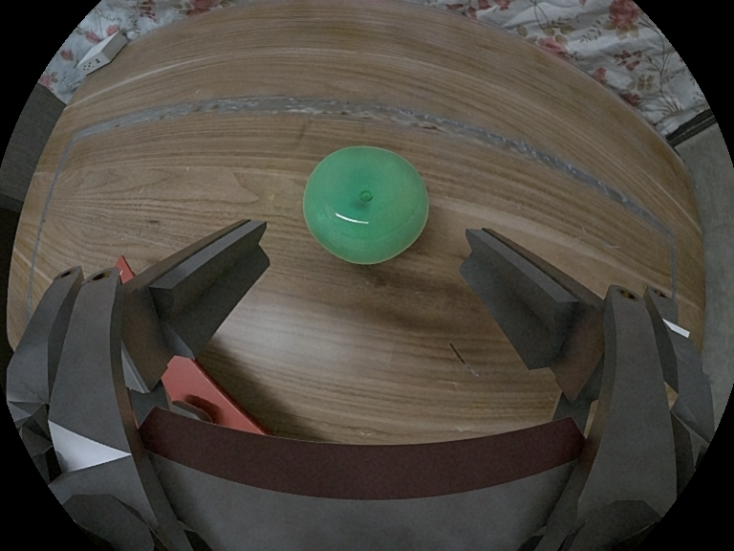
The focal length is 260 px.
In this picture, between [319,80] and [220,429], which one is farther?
[319,80]

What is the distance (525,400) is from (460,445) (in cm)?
23.1

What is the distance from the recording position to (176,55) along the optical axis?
22.3 cm

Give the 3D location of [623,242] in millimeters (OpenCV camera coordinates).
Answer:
(301, -39, 203)

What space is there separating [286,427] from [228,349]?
77mm

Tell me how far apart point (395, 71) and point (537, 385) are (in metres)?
0.335

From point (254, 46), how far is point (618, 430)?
0.400m

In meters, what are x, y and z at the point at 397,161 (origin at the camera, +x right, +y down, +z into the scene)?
(0.016, -0.060, 0.130)

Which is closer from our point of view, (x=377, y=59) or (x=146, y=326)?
(x=146, y=326)

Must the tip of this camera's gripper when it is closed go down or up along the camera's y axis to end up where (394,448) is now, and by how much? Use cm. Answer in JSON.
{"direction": "down", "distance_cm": 3.3}

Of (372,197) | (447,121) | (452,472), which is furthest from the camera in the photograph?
(447,121)

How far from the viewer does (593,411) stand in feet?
0.597

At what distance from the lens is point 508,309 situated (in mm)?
69

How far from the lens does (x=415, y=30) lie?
0.745ft

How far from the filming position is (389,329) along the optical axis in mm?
189

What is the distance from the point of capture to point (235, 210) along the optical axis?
19.6 cm

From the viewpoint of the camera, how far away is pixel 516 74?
8.79 inches

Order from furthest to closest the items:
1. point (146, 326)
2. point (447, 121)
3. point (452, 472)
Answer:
point (447, 121) → point (146, 326) → point (452, 472)

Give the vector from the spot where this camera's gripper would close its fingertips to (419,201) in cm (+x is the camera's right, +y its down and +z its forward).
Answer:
(2.7, -2.0, 1.1)

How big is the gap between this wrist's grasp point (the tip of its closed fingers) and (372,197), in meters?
0.020

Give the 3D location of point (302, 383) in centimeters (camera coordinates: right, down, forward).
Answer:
(-4.9, 8.1, 18.3)

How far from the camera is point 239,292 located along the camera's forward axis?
0.079 m

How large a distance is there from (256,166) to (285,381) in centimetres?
17.8

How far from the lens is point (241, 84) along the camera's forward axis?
21.2 cm

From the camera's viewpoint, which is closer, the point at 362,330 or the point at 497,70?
the point at 362,330

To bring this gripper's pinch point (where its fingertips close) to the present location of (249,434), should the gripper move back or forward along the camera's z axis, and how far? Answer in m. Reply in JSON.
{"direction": "back", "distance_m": 0.100}

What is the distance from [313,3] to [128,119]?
31.2 centimetres
